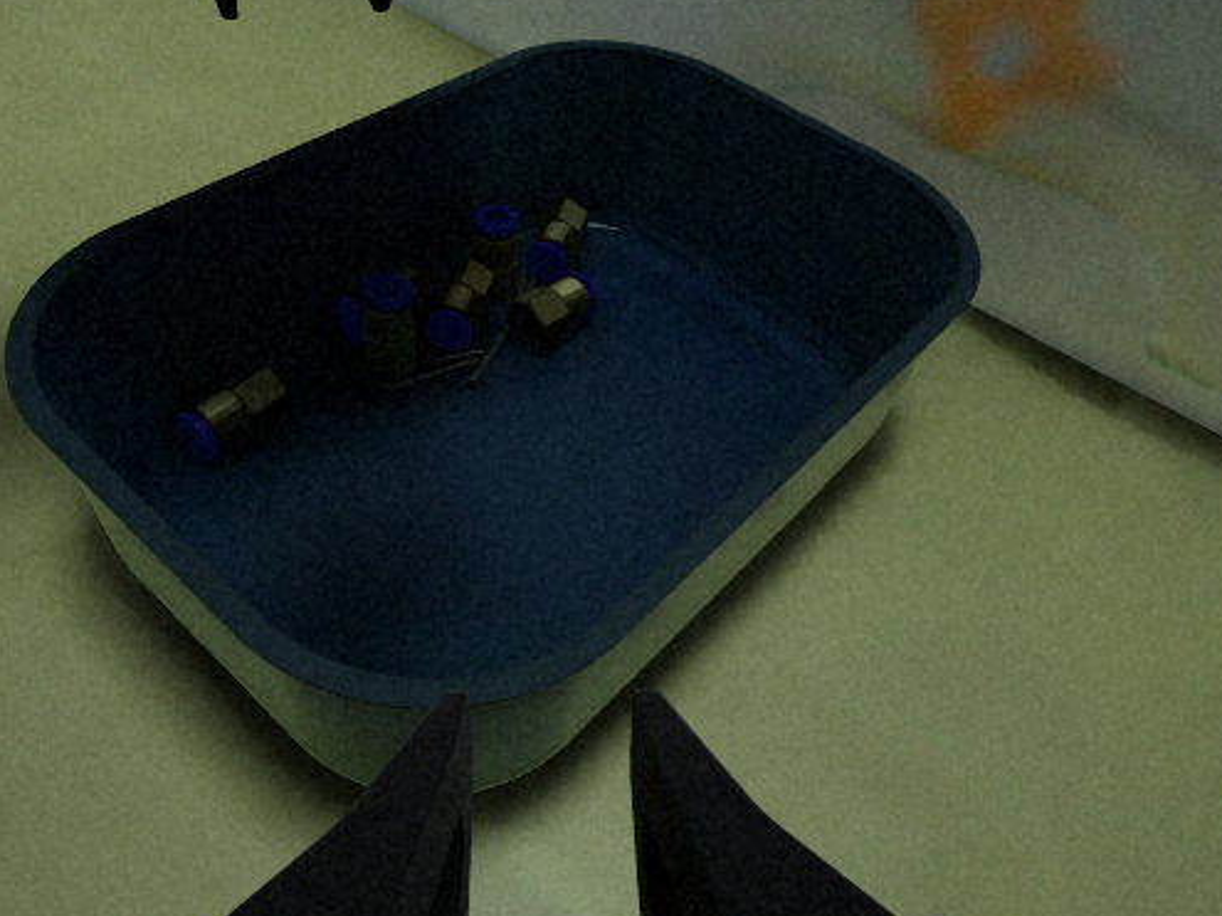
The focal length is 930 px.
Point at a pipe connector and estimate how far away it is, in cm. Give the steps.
Position in the image: (475, 290)
Edge pixels: (439, 347), (481, 264)
Apparent span = √((481 − 439)² + (347 − 264)²) = 93 px
Physical span ≈ 3.2 cm
Depth = focal length × physical span / apparent span = 930 × 3.2 / 93 = 32.0 cm
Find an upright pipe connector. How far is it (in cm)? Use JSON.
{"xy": [490, 248], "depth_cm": 30.5}
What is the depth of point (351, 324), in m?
0.303
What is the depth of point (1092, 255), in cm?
29.9
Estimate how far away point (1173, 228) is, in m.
0.277
